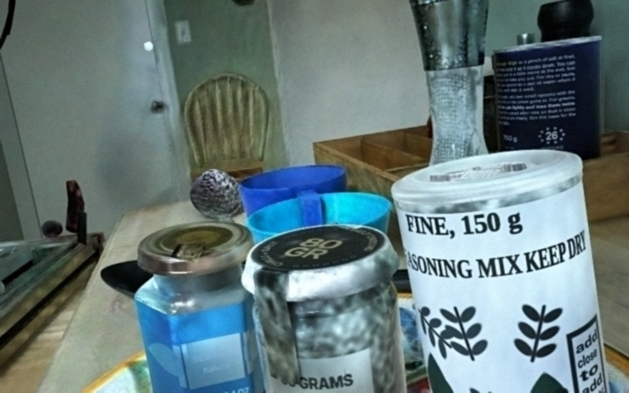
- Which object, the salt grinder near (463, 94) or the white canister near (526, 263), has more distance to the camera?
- the salt grinder
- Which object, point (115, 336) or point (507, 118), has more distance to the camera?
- point (507, 118)
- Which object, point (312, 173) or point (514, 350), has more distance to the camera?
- point (312, 173)
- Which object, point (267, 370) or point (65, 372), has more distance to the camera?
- point (65, 372)
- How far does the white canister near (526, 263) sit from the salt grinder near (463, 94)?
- 33.6 cm
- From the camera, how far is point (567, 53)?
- 44.0 cm
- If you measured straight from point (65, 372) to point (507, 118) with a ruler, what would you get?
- 38.7 cm
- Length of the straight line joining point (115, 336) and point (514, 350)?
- 29.3 cm
